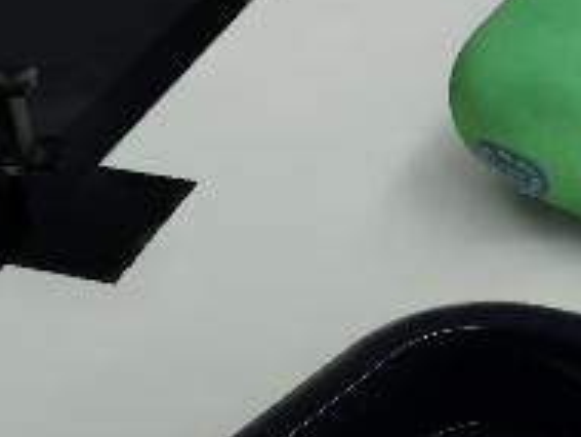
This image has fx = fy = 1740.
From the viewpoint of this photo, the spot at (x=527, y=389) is 40.3 cm away.
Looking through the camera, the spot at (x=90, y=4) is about 60.9 cm away.
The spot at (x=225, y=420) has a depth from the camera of 42.7 cm.
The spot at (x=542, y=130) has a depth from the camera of 44.9 cm.
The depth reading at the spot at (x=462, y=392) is 40.7 cm.
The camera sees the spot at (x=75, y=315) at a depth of 46.7 cm.
